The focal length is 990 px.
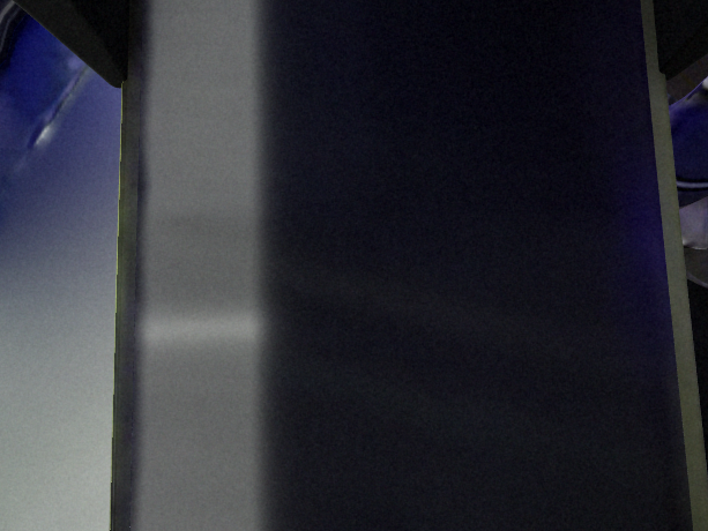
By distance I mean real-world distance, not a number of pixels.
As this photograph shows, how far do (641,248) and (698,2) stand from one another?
3.3cm

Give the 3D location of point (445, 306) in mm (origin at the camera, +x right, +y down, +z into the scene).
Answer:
(12, 6, 136)

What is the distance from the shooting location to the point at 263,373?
134mm

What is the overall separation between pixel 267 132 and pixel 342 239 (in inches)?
0.75

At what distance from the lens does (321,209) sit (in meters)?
0.139

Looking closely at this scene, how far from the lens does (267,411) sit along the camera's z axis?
0.436 feet

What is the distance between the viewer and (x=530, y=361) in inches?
5.31

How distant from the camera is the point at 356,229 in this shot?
0.139 meters

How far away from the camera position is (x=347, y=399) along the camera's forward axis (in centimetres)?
13.3

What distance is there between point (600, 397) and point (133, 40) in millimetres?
83

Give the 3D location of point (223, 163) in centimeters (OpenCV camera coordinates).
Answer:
(-1.9, -1.4, 14.0)

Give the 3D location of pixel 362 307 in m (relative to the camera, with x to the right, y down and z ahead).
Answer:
(0.001, 0.006, 0.136)

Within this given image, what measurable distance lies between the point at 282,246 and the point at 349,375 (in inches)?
0.79

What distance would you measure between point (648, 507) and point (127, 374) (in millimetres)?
71

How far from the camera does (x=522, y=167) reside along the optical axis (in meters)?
0.141

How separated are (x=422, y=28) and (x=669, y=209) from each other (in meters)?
0.044

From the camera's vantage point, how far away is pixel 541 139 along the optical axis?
0.466ft

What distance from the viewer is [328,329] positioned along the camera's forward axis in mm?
135
